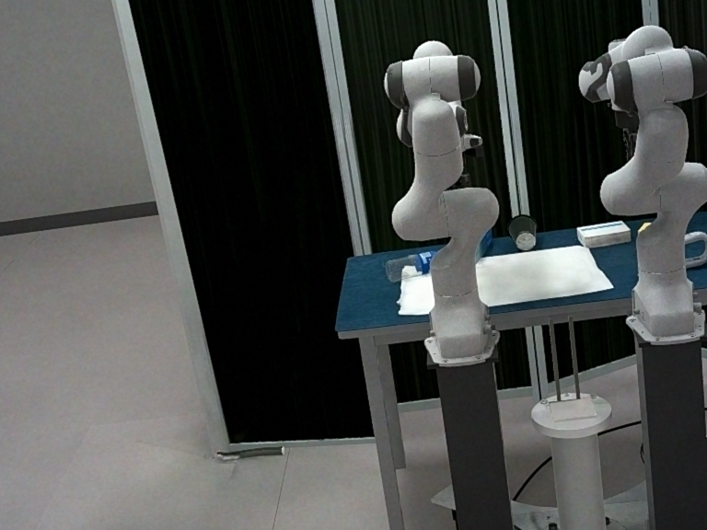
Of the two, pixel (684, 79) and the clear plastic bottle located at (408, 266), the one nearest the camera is pixel (684, 79).
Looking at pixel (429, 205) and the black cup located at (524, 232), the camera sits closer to pixel (429, 205).
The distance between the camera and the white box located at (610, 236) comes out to 11.3 feet.
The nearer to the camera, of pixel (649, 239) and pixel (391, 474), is pixel (649, 239).
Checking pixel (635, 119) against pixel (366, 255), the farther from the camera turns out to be pixel (366, 255).
